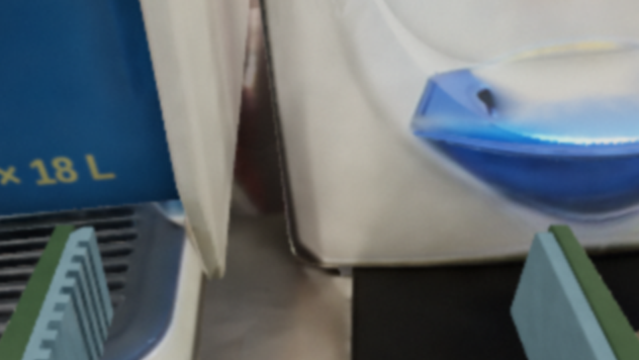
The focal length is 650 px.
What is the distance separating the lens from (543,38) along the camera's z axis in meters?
0.352

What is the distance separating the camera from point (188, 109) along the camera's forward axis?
24.4 centimetres

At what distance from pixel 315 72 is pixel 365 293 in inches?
4.89

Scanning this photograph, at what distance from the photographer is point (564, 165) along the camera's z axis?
308 millimetres

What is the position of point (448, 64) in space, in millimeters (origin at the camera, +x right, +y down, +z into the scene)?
(63, -57, 333)

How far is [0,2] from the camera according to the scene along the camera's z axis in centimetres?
23.3

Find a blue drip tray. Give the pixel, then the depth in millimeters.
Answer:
(636,151), 289 millimeters

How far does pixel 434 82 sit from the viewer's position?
0.983ft

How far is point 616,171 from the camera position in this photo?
311 mm

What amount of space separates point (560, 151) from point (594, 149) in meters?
0.015

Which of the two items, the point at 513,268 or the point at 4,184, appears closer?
the point at 4,184

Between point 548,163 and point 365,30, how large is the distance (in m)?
0.104

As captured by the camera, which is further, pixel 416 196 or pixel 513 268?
pixel 513 268

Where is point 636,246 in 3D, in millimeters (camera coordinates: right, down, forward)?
(169, 36, 361)

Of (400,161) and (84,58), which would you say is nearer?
(84,58)

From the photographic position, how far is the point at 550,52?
1.171ft

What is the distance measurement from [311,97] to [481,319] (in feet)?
0.462

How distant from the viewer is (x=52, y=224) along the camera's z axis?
28.0 cm
